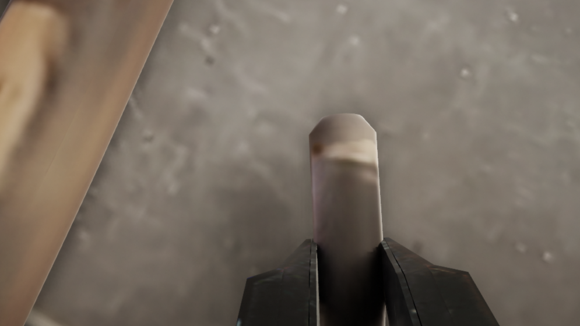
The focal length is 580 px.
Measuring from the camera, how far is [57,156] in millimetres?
128

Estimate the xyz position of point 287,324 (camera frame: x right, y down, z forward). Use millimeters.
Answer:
(0, 25, 88)

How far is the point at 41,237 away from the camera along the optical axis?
0.427 ft

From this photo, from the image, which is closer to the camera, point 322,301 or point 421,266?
point 421,266

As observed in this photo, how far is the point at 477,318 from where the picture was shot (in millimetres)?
87

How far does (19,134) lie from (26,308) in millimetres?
42

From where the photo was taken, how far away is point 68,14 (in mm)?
127

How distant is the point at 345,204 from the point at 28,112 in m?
0.07

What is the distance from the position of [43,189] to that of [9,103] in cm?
2.0

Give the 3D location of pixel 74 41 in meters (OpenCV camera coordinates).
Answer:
(-0.047, -0.027, 0.127)

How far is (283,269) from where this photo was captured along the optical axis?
10.9 centimetres

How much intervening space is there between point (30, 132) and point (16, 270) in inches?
1.20

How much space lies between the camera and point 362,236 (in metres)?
0.13

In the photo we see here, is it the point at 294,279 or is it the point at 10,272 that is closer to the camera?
the point at 294,279

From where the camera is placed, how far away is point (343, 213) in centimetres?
12.6

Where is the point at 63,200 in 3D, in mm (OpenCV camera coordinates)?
(-52, 9, 132)

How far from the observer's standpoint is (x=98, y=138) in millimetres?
136

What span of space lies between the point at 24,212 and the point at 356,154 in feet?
0.24

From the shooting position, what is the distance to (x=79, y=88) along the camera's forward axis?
0.421ft

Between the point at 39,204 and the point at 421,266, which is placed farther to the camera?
the point at 39,204
